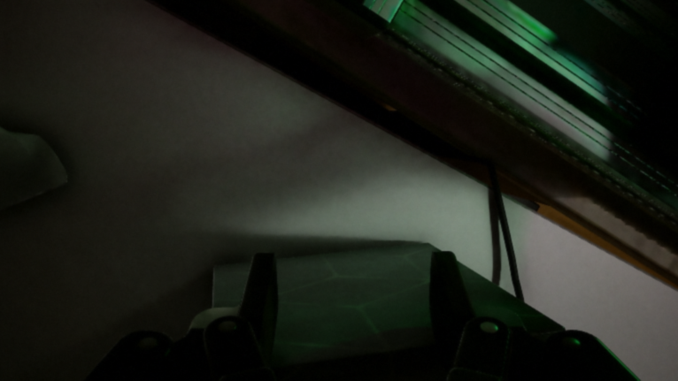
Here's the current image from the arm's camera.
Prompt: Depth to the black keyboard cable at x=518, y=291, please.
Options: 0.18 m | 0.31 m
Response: 0.31 m

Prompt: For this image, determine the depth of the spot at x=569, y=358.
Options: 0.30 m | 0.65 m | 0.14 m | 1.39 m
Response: 0.14 m

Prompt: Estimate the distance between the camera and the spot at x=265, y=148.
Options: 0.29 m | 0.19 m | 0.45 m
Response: 0.29 m

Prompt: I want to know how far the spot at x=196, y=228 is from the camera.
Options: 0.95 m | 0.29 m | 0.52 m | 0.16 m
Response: 0.29 m

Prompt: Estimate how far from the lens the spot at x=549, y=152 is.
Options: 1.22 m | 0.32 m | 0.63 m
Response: 0.32 m

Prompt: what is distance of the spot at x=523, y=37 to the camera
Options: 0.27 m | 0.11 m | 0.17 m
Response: 0.27 m

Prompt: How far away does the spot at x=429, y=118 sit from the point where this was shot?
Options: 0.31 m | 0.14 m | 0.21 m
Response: 0.31 m

